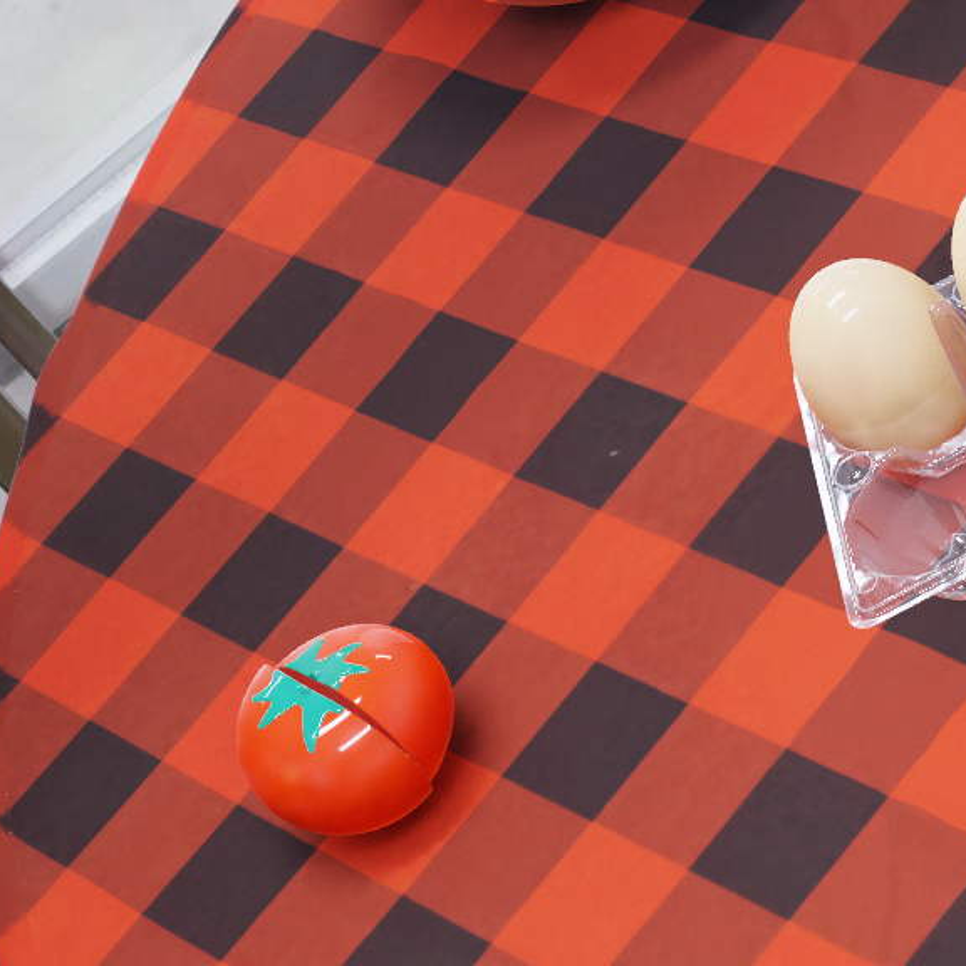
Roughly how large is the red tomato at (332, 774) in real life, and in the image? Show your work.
Physical size ≈ 5.1 cm
Endpoints: (238, 718), (402, 816)
Size in pixels = sqrt((402 - 238)^2 + (816 - 718)^2) = 191 px
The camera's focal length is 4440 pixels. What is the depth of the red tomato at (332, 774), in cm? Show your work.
Distance = focal length * physical size / size in pixels = 4440 * 5.1 / 191 = 118.6 cm
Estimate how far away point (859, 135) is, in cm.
126.1
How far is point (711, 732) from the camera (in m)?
1.133
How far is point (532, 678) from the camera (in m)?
1.185
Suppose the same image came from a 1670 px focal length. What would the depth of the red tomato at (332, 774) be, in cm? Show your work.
Distance = focal length * physical size / size in pixels = 1670 * 5.1 / 191 = 44.6 cm
